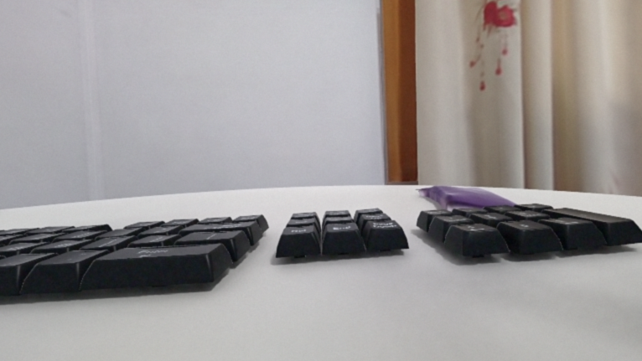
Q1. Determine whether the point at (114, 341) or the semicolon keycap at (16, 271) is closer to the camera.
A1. point at (114, 341)

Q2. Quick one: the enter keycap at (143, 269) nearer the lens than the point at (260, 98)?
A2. Yes.

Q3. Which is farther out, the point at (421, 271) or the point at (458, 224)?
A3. point at (458, 224)

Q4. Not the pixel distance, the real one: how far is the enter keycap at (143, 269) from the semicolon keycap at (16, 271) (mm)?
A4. 40

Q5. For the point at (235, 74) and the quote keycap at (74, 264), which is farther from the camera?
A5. point at (235, 74)

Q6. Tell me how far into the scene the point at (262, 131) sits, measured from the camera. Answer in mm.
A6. 645

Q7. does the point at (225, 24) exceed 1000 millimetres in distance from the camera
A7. No.

